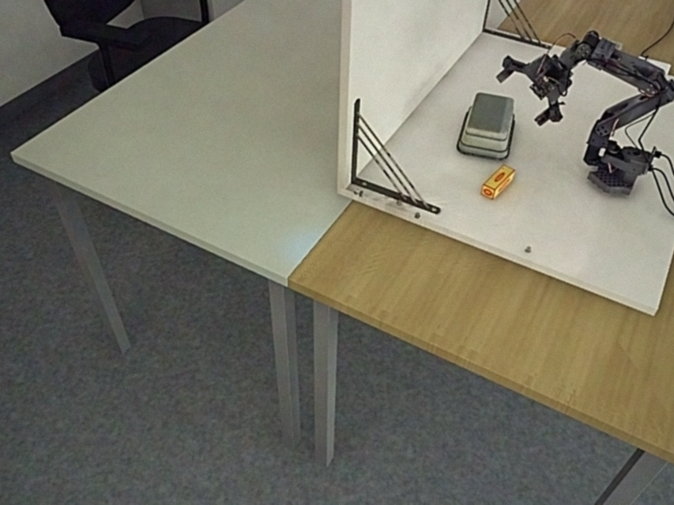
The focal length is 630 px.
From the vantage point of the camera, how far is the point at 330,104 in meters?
1.50

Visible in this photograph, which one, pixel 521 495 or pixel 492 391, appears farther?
pixel 492 391

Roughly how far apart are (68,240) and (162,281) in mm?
405

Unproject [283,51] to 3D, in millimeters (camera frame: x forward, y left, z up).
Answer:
(1667, 141, 529)

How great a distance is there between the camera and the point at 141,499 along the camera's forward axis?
158.5 centimetres

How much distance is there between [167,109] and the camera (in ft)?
4.83

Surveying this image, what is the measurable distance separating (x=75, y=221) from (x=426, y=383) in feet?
3.42

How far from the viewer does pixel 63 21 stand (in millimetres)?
1946

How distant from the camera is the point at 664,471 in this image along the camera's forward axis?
166.1 centimetres

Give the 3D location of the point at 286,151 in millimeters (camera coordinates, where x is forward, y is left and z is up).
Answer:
(1370, 109, 218)

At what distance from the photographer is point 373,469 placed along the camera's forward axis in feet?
5.42

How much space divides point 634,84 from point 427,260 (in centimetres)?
47.9

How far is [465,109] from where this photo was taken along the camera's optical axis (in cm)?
146.4

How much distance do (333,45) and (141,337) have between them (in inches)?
40.42

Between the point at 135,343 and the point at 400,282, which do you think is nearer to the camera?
the point at 400,282

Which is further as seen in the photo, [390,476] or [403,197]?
[390,476]

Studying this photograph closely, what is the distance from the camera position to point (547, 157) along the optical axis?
1.34 meters
